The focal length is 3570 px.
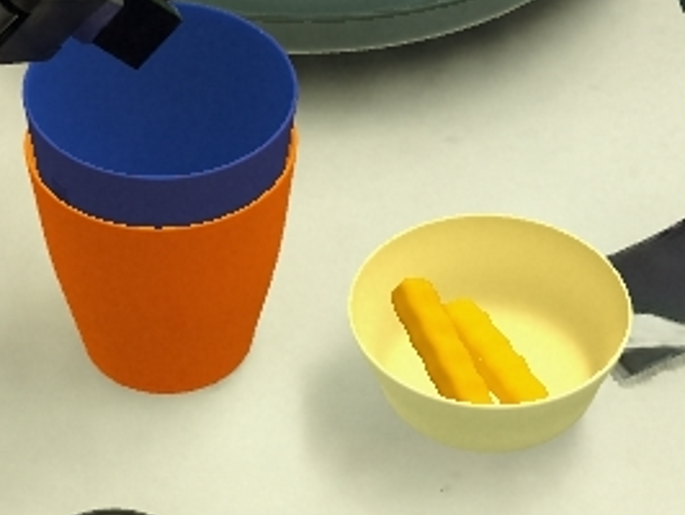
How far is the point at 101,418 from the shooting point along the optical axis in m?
1.049

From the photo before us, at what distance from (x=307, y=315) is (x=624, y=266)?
99mm

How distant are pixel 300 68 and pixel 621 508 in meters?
0.221

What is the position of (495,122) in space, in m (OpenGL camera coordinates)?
(0.049, 0.044, -1.150)

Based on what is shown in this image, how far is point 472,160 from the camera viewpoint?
113.6 centimetres

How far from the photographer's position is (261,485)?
102.9cm

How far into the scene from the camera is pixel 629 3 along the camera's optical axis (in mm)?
1197

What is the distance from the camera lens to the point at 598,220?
3.659ft

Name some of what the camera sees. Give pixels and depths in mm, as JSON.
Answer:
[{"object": "orange cup", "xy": [142, 289], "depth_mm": 1011}, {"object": "yellow food", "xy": [462, 387], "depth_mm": 1028}]

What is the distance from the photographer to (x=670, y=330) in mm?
1071

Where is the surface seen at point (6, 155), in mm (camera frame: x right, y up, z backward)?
(-107, 32, -1137)

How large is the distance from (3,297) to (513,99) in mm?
186

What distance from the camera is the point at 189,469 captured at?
3.390 feet

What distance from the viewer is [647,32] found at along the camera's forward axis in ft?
3.889

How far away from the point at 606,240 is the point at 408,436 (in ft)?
0.350
